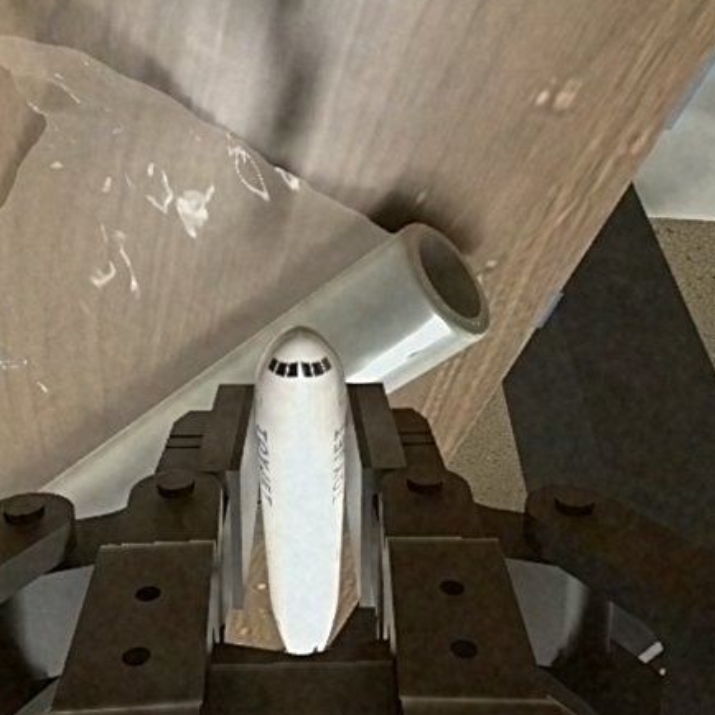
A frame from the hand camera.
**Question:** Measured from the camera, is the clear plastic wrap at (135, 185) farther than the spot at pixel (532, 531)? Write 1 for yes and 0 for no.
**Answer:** 1

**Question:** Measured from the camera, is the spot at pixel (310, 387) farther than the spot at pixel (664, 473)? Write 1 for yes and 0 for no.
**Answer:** 0

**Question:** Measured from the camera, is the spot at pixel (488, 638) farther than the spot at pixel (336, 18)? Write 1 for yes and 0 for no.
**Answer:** 0

